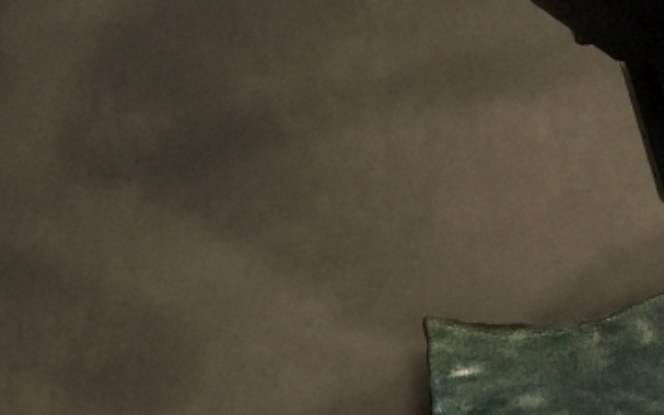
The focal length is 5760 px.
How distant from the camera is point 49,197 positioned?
56.39 inches

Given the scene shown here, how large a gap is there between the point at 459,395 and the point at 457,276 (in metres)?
0.057

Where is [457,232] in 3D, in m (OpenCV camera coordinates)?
(0.031, 0.006, 1.418)

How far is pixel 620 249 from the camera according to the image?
141.2 centimetres

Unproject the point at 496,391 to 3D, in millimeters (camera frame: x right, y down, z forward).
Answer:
(39, 44, 1362)

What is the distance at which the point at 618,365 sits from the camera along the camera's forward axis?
1364 millimetres

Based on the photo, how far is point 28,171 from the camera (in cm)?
143.7

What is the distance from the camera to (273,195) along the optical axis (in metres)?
1.428

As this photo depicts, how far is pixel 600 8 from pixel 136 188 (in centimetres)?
28.1

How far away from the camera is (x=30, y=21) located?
4.791ft

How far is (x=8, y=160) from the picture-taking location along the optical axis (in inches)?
56.65

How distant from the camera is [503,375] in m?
1.364

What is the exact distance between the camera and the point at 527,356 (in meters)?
1.366

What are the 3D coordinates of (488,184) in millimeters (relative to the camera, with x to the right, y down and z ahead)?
(39, -6, 1425)
